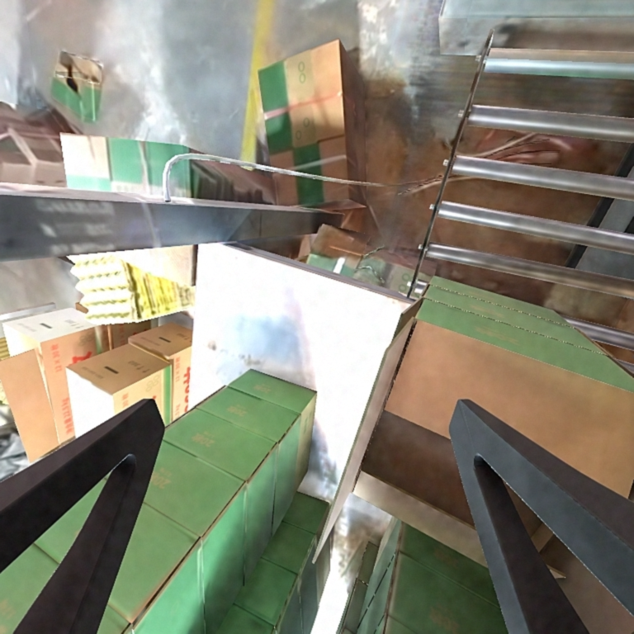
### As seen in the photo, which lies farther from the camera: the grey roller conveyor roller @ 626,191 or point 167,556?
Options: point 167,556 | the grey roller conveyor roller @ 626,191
the grey roller conveyor roller @ 626,191

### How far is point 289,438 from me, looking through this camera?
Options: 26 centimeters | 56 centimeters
56 centimeters

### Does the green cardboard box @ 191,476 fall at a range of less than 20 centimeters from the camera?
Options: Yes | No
No

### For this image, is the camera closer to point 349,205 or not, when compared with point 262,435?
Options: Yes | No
No

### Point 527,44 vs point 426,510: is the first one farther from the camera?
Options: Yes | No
Yes

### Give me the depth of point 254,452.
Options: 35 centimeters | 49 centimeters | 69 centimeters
49 centimeters

